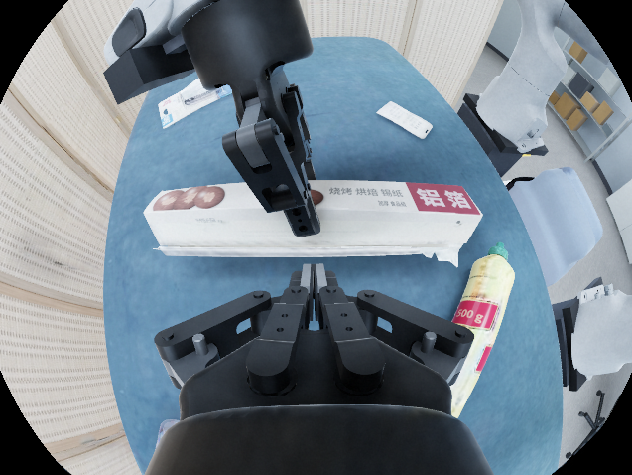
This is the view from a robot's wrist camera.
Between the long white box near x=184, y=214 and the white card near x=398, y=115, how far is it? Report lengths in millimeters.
382
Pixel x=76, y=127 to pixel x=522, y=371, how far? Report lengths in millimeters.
1402
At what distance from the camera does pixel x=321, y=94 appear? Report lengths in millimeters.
399
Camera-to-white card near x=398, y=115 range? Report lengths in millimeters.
372
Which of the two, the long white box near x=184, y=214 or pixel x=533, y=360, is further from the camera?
pixel x=533, y=360
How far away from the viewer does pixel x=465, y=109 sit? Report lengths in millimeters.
415
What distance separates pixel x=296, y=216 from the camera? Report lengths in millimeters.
165
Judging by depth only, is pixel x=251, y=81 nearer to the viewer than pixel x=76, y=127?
yes
